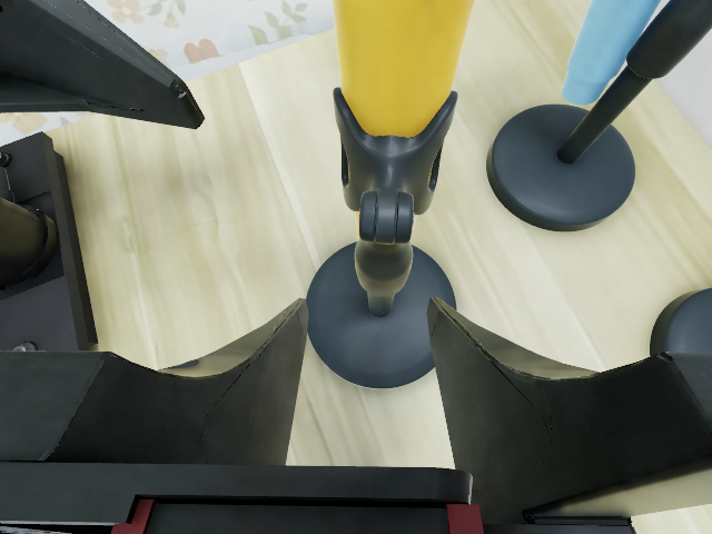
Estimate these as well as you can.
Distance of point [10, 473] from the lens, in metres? 0.03 metres
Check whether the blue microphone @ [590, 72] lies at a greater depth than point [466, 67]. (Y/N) N
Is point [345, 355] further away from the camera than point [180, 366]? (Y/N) Y
